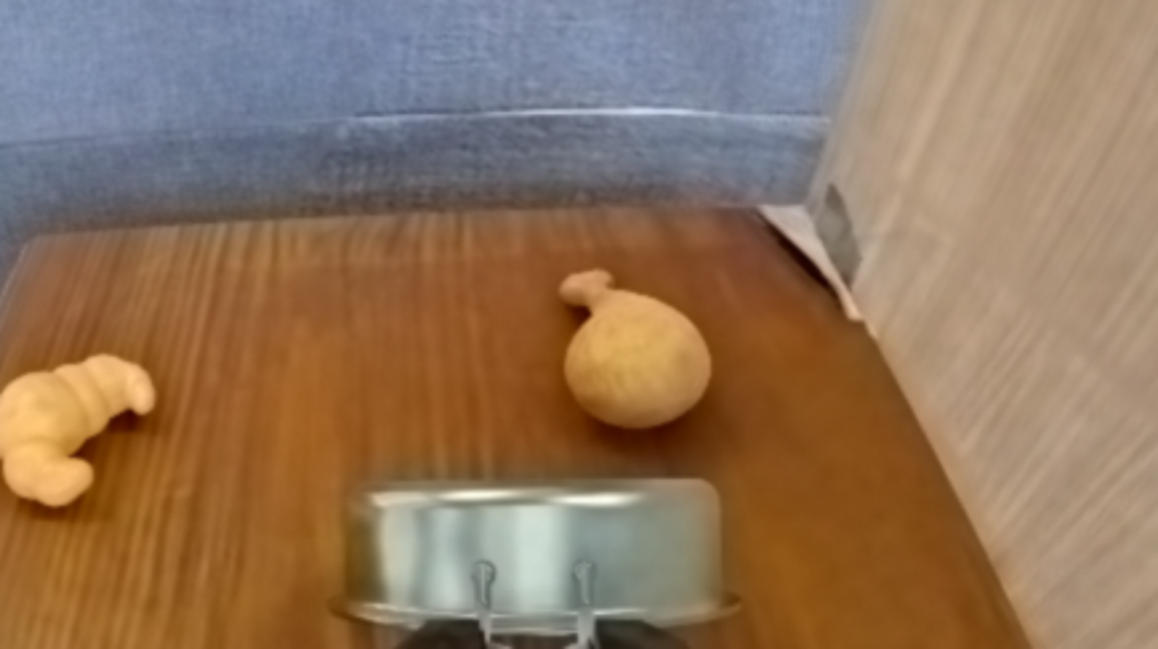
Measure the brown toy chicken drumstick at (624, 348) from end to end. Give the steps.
Physical size: about 4.4 cm
Opposite edges: (567, 353), (705, 343)
Size in the image = sqrt((705 - 567)^2 + (353 - 343)^2) = 138 px
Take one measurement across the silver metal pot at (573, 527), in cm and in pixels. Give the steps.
Physical size: about 8.3 cm
Opposite edges: (346, 590), (720, 590)
Size in the image = 720 - 346 = 374 px
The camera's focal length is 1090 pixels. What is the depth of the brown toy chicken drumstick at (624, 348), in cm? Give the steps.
Depth = focal length * physical size / size in the image = 1090 * 4.4 / 138 = 34.8 cm
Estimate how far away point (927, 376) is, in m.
0.361
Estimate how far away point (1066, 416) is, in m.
0.275
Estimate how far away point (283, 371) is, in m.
0.382
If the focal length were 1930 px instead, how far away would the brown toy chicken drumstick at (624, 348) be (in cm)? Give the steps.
Depth = focal length * physical size / size in the image = 1930 * 4.4 / 138 = 61.5 cm
